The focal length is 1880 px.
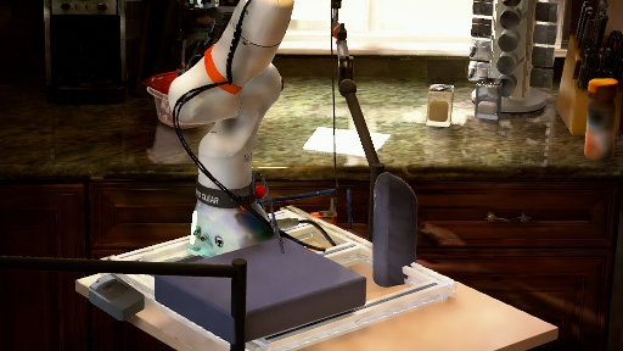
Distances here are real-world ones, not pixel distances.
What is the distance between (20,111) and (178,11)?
0.460 m

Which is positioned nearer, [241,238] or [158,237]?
[241,238]

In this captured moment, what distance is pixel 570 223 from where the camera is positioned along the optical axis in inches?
168.32

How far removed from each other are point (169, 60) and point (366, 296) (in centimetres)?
105.1

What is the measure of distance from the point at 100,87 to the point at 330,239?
0.823 m

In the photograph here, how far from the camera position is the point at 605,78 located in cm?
422.2

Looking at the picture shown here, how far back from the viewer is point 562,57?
477.3 centimetres

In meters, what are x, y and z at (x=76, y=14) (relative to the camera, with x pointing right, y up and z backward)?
(-0.553, 0.379, -4.415)

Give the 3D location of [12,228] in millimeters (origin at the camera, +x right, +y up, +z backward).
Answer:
(-666, -118, -4185)

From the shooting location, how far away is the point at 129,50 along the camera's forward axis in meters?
4.691

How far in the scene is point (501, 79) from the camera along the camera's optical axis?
4.479 m

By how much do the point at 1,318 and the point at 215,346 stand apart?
2.893 feet

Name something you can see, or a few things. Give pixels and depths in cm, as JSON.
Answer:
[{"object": "spice rack", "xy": [512, 61], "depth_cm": 446.8}, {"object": "bottle", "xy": [601, 115], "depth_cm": 420.3}, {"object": "salt shaker", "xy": [487, 94], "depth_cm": 445.9}, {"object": "spice jar", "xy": [443, 105], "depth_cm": 440.5}, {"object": "drawer", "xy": [499, 216], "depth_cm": 426.3}]

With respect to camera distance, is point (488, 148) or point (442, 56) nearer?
point (488, 148)

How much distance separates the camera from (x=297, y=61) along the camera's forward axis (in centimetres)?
473.0

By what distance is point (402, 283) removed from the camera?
3.844 metres

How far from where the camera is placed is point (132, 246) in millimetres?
4220

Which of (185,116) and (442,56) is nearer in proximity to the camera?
(185,116)
